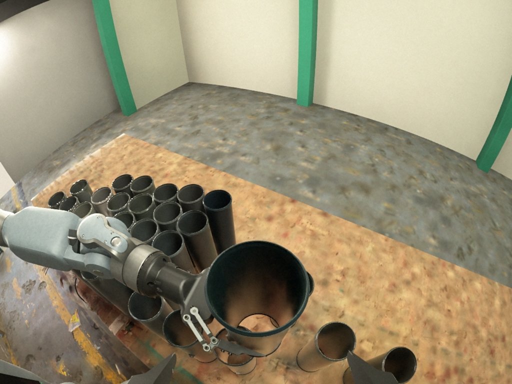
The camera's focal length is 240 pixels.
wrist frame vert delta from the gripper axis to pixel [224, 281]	5 mm up
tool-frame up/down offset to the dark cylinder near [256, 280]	11 mm down
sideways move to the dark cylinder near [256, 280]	2 mm to the left
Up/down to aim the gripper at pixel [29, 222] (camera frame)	up
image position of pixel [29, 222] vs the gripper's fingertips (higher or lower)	higher
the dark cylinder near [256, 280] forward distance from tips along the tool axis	155 mm
